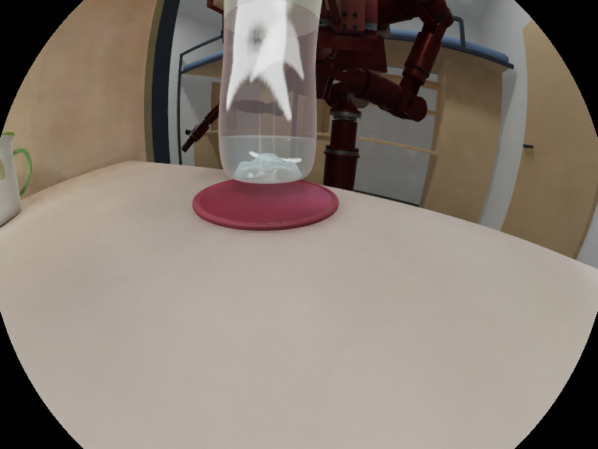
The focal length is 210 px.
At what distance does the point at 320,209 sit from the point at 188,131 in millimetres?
965

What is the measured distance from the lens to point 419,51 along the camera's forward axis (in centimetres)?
35.7

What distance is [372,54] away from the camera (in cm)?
52.9

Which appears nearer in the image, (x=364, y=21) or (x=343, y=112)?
(x=364, y=21)

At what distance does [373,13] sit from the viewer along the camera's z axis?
10.9 cm

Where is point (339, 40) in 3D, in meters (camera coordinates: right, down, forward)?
(0.038, -0.173, 0.148)

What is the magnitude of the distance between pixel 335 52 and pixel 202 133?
0.722 metres

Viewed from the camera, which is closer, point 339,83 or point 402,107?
point 402,107

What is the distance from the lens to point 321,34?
131mm

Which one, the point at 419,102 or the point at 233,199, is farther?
the point at 419,102

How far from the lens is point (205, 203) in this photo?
0.372 feet

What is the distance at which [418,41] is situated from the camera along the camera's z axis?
0.350m

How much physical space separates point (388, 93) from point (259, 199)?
39.0 centimetres

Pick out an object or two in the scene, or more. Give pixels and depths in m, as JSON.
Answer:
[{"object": "bottle", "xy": [253, 47], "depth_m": 0.074}, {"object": "dark red round coaster", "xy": [257, 213], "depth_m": 0.103}]

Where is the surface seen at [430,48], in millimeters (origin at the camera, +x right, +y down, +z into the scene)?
(334, -447, 341)

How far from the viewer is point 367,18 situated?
0.372 feet

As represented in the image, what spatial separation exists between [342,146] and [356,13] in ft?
2.211

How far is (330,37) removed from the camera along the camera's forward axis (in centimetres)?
13.9
